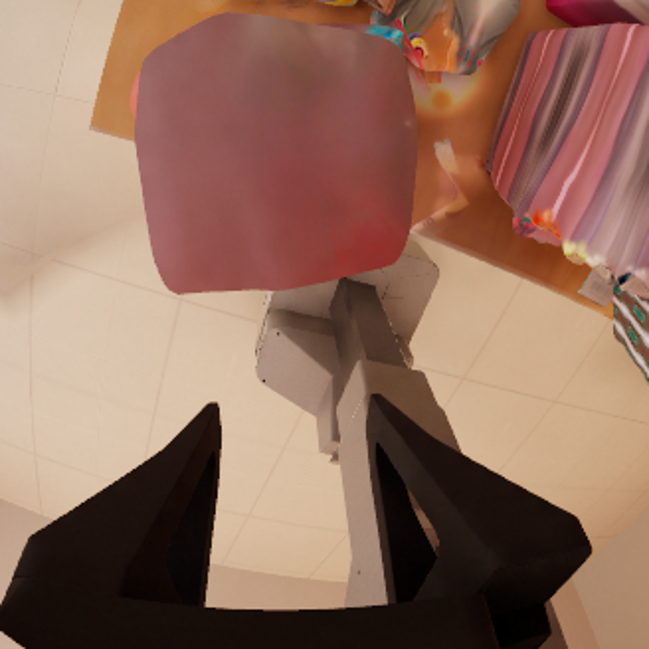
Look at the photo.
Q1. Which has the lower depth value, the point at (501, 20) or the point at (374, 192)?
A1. The point at (374, 192)

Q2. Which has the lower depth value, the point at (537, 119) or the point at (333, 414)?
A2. The point at (537, 119)

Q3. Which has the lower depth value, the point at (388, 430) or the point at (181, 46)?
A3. The point at (388, 430)

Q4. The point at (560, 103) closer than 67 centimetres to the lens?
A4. Yes

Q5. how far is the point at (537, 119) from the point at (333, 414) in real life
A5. 93.1 centimetres

